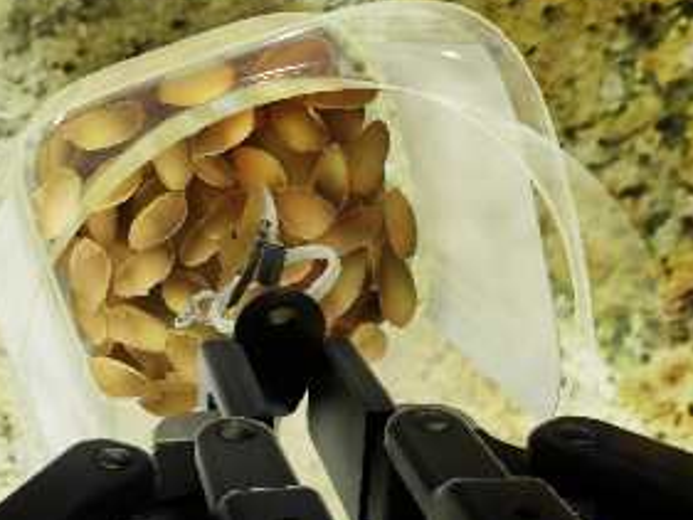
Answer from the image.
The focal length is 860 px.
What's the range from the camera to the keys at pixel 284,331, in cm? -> Close to 16.2 cm.
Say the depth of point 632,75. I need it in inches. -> Maybe 12.9 in.
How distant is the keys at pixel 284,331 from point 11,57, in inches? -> My estimate is 6.6 in.
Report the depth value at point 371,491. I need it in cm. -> Somewhere near 14.0 cm.
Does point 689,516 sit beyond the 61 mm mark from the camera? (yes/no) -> Yes.
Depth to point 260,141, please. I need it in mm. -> About 269 mm from the camera.
